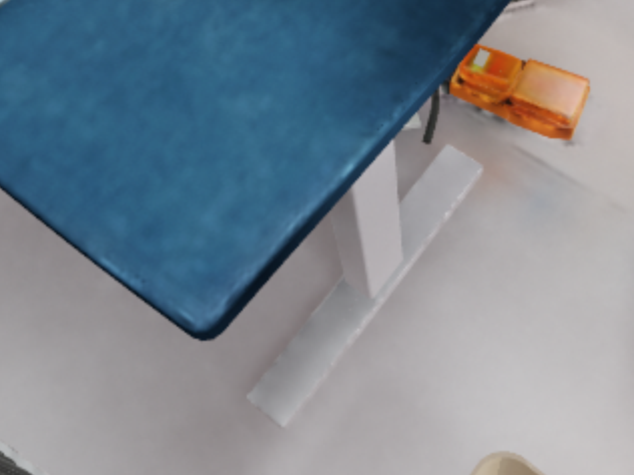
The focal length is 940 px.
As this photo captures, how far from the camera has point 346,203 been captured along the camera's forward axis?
1.106 m

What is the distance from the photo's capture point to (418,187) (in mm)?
1463

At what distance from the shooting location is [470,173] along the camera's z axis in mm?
1463

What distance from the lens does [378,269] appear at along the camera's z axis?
4.372 ft

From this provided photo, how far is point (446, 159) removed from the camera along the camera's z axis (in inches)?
58.13

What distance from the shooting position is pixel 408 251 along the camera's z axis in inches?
56.12

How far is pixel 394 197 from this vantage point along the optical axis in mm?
1200

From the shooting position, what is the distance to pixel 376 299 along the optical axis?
4.601 feet
